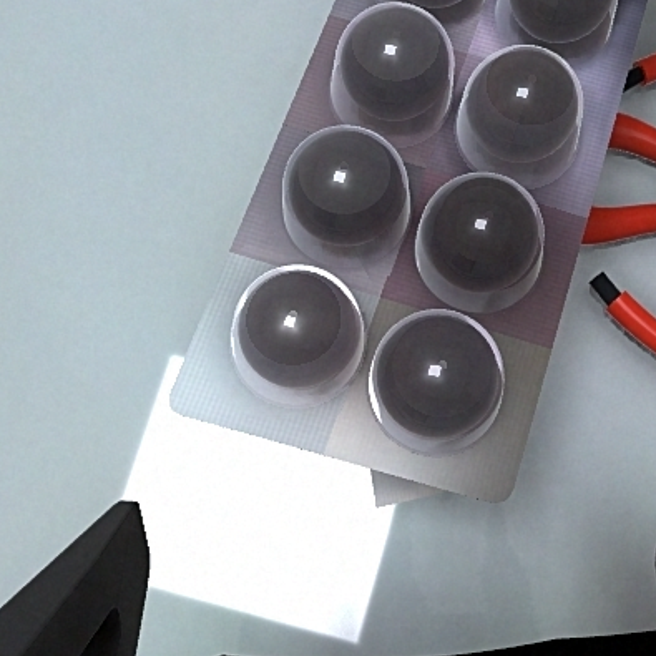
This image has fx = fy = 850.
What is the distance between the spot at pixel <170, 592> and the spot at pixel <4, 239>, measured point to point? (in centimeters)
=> 11.0
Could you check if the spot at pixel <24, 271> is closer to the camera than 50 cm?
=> Yes.
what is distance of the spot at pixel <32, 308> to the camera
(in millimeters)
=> 248
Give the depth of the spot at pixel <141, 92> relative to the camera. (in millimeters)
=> 260
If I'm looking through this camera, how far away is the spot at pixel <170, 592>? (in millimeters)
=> 231
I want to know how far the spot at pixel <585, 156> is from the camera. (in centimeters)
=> 17.5
